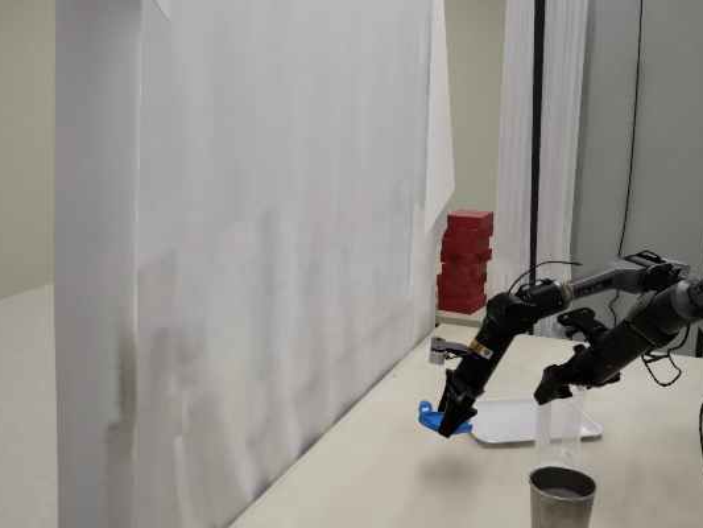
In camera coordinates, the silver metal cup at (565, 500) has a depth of 1.00 m.
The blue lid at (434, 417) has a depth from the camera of 1.36 m.
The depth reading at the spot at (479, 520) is 1.21 m.
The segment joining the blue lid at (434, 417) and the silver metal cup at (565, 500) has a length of 0.39 m.
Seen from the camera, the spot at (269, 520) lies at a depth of 1.20 m.
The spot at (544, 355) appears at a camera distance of 1.94 m.
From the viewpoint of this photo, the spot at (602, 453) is 1.44 m away.
